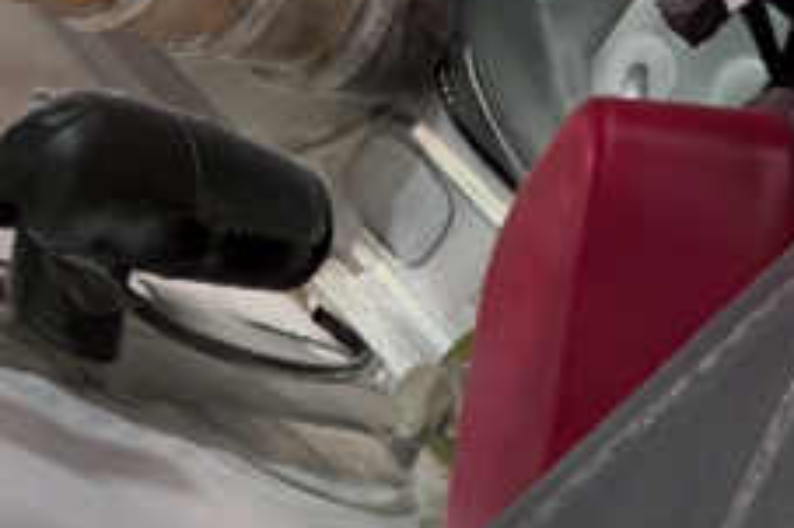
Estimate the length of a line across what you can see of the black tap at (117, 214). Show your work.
Physical size ≈ 13.4 cm
Edge pixels: (10, 257), (279, 150)
Size in the image = √((279 - 10)² + (257 - 150)²) = 289 px
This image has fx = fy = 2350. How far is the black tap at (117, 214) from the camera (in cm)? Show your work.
Distance from the camera = focal length × physical size / size in the image = 2350 × 13.4 / 289 = 109.0 cm
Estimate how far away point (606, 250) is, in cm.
85.5
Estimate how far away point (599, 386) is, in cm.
84.3
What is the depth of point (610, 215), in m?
0.857
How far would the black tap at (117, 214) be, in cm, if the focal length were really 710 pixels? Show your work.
Distance from the camera = focal length × physical size / size in the image = 710 × 13.4 / 289 = 32.9 cm
